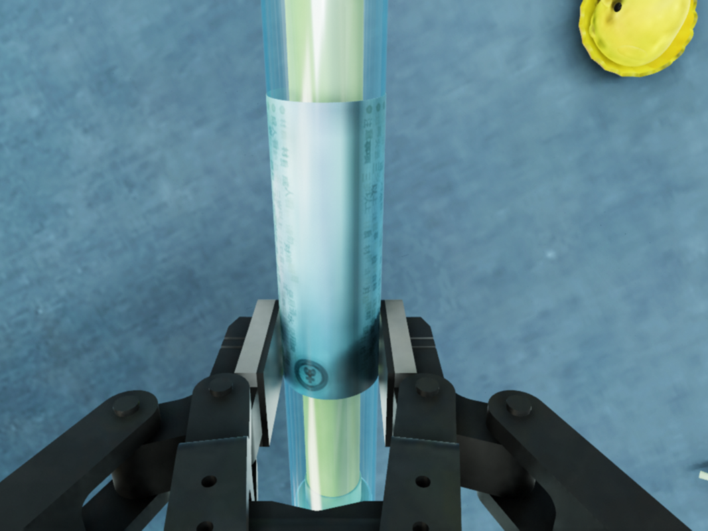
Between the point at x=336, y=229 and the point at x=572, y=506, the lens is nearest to the point at x=572, y=506.
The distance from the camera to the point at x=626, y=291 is 27.3 cm.
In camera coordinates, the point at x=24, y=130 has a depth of 26.1 cm.
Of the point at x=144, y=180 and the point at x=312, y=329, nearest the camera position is the point at x=312, y=329.
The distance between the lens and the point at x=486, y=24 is 25.6 cm.
